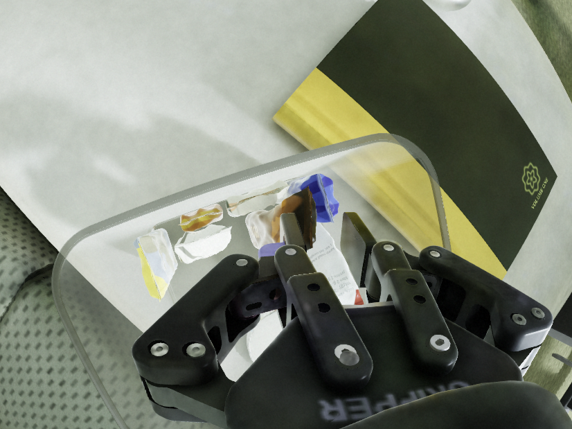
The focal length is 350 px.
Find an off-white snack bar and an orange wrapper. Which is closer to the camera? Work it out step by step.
Off-white snack bar: at (255, 198), depth: about 19.8 cm
Orange wrapper: at (202, 219), depth: about 23.6 cm
Comparison: 19.8 < 23.6
Closer to the camera: off-white snack bar
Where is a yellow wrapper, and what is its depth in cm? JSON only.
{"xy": [154, 263], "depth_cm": 18.8}
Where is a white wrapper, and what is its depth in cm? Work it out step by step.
Position in the image: (221, 238)
Opposite edges: (175, 251), (230, 233)
Span in the image = sqrt((230 - 175)^2 + (251 - 233)^2) = 58 px
True span: about 3.1 cm
Depth = focal length * true span / span in the image = 350 * 3.1 / 58 = 18.7 cm
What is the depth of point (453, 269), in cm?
11.4
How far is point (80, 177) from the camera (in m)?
0.249
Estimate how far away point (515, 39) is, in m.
0.263
